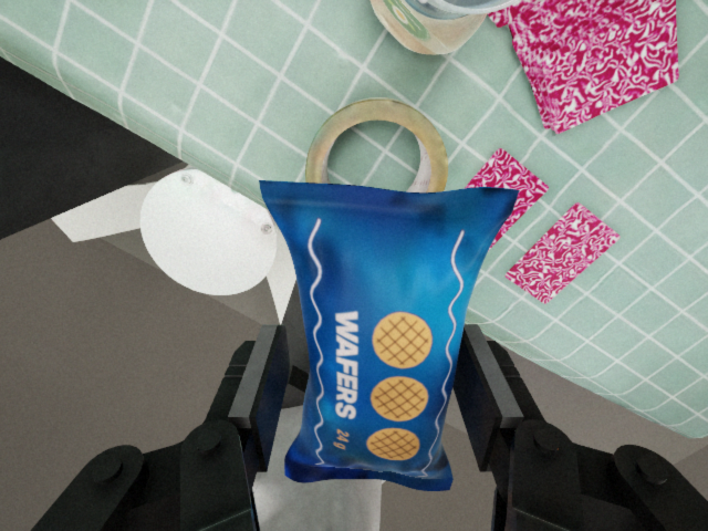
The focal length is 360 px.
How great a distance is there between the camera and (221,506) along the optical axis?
6.6 centimetres

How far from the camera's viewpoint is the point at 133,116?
283 millimetres

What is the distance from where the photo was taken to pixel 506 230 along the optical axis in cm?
31.2

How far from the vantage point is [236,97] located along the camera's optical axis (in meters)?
0.269

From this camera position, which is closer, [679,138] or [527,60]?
[527,60]

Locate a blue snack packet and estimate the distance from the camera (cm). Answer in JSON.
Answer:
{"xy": [383, 329], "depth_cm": 9.1}

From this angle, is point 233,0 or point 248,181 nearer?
point 233,0

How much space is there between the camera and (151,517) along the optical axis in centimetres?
7.3

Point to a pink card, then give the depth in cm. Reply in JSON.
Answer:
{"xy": [552, 250], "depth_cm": 31.9}

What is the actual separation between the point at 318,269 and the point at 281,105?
0.222m

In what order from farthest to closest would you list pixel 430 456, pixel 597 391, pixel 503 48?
pixel 597 391 > pixel 503 48 > pixel 430 456

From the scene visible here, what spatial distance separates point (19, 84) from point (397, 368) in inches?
22.66

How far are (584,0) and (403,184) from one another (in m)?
0.167

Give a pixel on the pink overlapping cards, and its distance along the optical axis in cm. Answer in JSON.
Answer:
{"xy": [543, 24], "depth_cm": 24.2}

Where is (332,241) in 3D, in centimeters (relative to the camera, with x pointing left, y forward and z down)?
(0.6, 9.2, -0.6)

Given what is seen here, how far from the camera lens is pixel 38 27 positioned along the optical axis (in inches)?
9.88

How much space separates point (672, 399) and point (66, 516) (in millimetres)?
543

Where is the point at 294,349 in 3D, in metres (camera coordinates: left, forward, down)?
(0.079, 0.477, 0.112)

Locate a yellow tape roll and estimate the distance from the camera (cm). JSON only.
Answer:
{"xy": [431, 159], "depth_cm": 23.8}

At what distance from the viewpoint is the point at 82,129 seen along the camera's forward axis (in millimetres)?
437

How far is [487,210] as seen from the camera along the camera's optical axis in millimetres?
84
